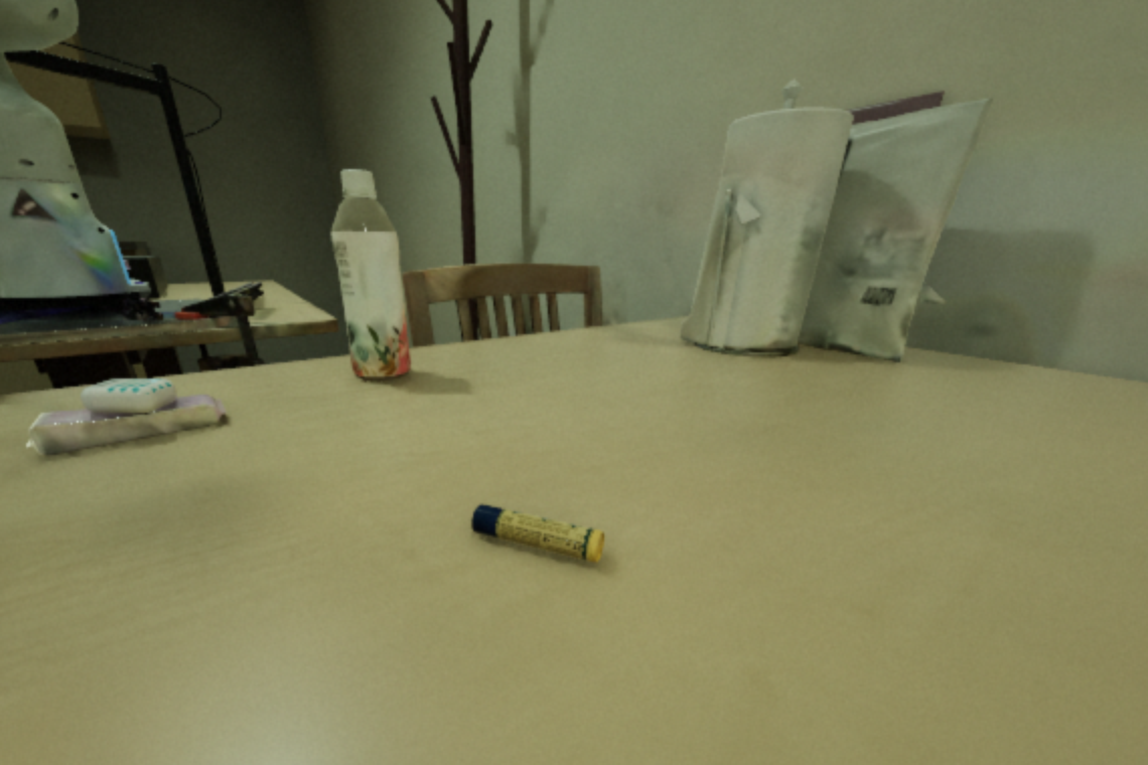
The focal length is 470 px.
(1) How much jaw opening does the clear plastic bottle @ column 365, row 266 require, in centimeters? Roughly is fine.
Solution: That'd be about 6 centimeters.
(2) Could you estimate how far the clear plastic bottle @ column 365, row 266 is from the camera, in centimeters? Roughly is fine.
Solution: It's roughly 48 centimeters from the lens.
